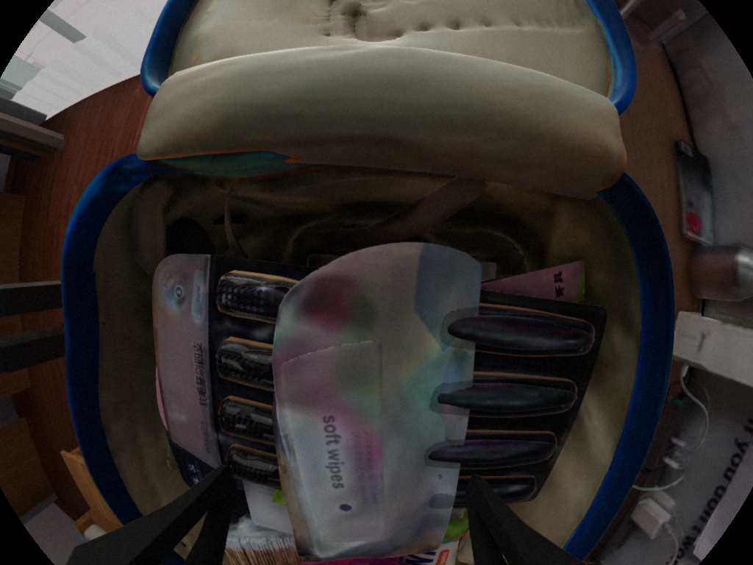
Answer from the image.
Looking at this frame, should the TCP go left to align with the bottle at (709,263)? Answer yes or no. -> No.
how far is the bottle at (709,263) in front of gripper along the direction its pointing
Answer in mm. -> 100 mm.
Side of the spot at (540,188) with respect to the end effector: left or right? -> Right.
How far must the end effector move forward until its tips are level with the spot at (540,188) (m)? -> 0.052 m.
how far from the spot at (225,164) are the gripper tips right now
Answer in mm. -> 134 mm.
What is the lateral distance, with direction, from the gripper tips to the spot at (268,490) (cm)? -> Left 6.1 cm.
